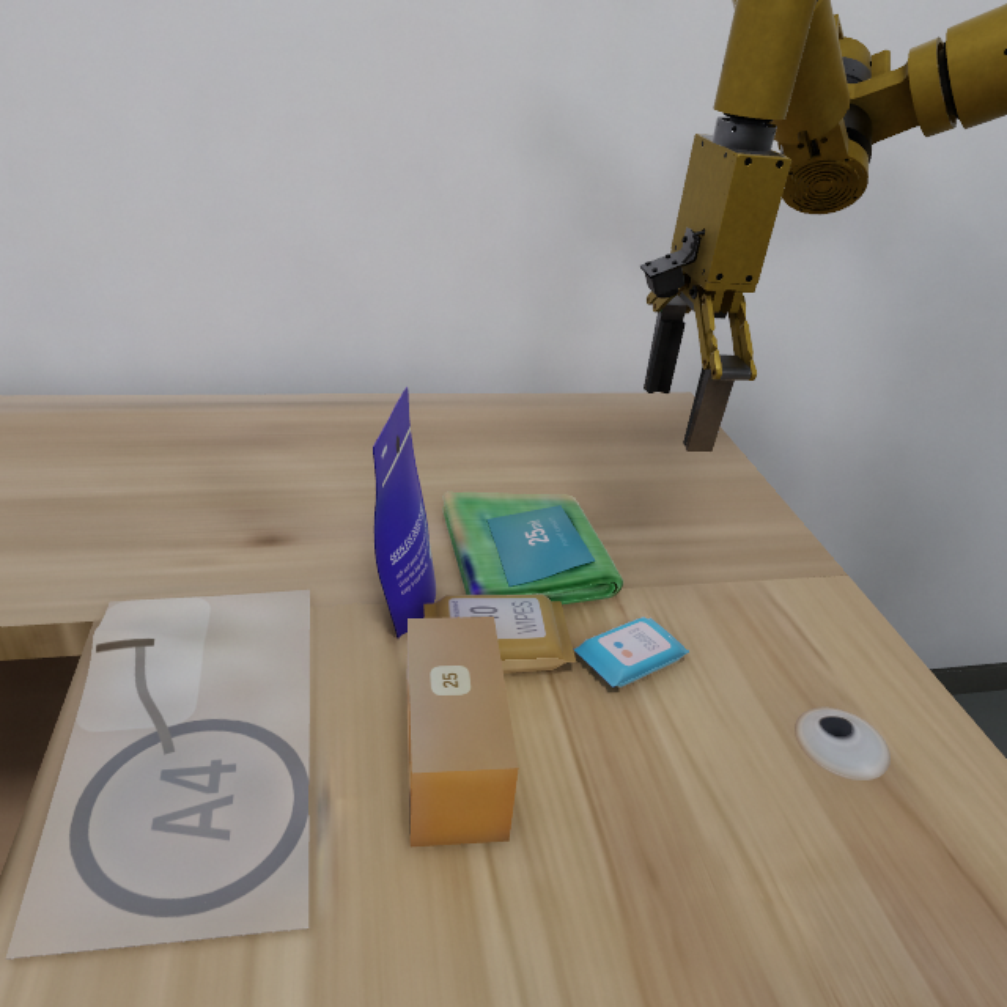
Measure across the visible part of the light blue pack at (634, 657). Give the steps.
Real size ≈ 5.2 cm
Edge pixels: (620, 626), (643, 676)
Size in the image = √((643 - 620)² + (676 - 626)²) = 55 px
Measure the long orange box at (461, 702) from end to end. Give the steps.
Real size ≈ 16.7 cm
Edge pixels: (460, 617), (465, 843)
Size in the image = √((465 - 460)² + (843 - 617)²) = 226 px
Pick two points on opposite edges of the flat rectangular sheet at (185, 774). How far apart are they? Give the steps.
Real size ≈ 17.9 cm
Edge pixels: (59, 774), (309, 774)
Size in the image = 309 - 59 = 250 px
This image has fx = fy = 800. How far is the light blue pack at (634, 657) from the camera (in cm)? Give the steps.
Depth = focal length × real size / size in the image = 800 × 5.2 / 55 = 75.6 cm
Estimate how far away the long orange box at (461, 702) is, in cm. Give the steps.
Depth = focal length × real size / size in the image = 800 × 16.7 / 226 = 59.1 cm
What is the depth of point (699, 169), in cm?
59.6
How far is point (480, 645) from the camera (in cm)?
61.9
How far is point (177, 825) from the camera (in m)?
0.556
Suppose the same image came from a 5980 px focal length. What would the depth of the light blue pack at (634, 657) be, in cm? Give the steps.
Depth = focal length × real size / size in the image = 5980 × 5.2 / 55 = 565.4 cm
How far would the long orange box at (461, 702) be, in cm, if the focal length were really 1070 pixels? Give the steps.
Depth = focal length × real size / size in the image = 1070 × 16.7 / 226 = 79.1 cm
